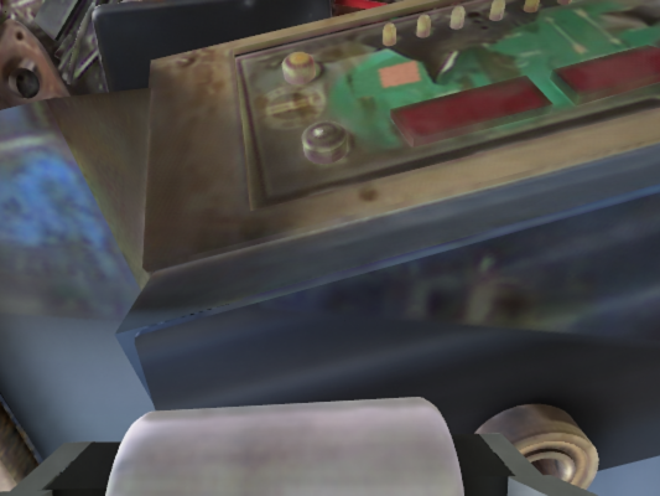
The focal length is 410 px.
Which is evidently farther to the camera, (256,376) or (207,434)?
(256,376)

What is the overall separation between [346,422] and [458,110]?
0.407ft

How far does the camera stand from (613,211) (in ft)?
0.319

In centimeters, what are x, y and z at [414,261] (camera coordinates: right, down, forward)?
(2.0, 0.3, 9.9)

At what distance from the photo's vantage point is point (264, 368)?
10.8cm

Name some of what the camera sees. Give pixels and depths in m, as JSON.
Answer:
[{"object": "rusty flange", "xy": [6, 62], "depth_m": 0.289}]

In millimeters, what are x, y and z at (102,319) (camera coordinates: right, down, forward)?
(-69, 22, 125)

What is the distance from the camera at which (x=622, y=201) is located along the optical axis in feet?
0.319

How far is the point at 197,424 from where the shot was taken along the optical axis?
70mm

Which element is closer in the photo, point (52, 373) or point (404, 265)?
point (404, 265)

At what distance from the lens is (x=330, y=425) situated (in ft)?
0.232

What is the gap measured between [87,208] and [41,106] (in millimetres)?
27

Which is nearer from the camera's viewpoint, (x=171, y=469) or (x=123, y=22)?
(x=171, y=469)

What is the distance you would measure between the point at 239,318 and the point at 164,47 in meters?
0.266

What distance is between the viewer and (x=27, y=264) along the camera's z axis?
116 millimetres

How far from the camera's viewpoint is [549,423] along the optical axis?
4.44 inches

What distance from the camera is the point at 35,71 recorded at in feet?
0.956

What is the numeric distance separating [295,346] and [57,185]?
2.97 inches
